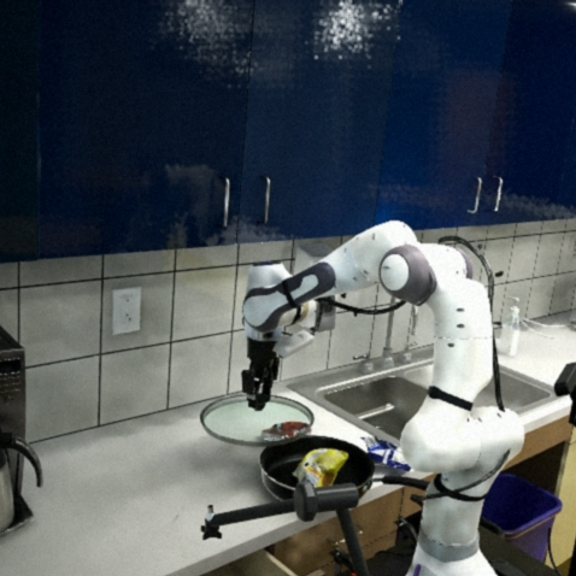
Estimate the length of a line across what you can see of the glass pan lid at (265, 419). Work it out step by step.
Real size ≈ 27.3 cm
Opposite edges: (200, 419), (314, 419)
Apparent size = 314 - 200 = 114 px
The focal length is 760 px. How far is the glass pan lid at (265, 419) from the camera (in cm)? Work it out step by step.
Depth = focal length · real size / apparent size = 760 · 27.3 / 114 = 182.0 cm
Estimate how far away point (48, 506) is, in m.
1.625
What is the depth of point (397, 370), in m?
2.657
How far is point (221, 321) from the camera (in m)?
2.185
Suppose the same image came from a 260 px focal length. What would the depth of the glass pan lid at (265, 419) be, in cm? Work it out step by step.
Depth = focal length · real size / apparent size = 260 · 27.3 / 114 = 62.3 cm
